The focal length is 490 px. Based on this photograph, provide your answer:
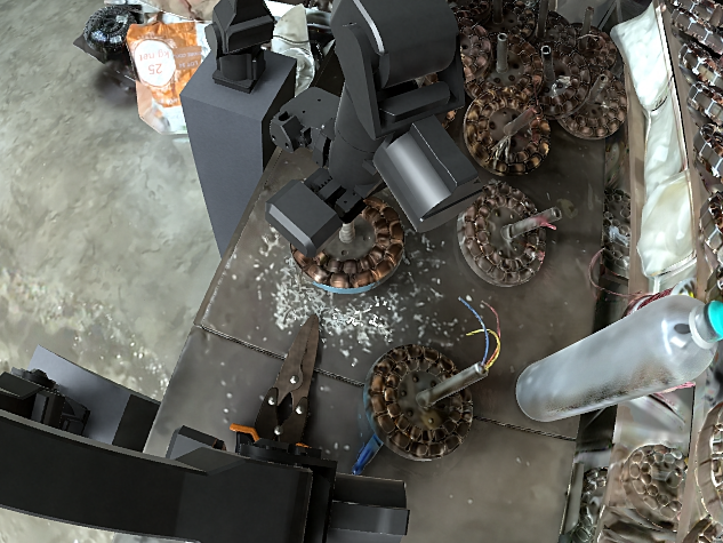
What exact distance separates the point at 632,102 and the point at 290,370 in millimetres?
692

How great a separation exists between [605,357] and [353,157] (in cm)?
28.4

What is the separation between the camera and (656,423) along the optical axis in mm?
514

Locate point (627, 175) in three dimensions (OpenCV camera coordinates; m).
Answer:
(0.560, -0.190, 0.903)

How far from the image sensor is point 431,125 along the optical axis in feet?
1.01

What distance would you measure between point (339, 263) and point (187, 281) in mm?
995

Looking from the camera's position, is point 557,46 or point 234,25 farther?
point 557,46

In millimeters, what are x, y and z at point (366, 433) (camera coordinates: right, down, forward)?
(4, 186, 537)

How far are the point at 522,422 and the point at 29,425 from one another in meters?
0.54

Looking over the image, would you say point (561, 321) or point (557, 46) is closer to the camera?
point (561, 321)

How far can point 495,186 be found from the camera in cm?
61.2

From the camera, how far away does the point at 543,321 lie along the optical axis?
619 millimetres

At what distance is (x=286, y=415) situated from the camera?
53.2 cm

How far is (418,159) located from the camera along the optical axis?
31.2cm

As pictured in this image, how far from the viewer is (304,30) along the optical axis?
1.31 m

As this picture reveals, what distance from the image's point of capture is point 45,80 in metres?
1.60

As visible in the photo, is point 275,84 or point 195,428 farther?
point 275,84
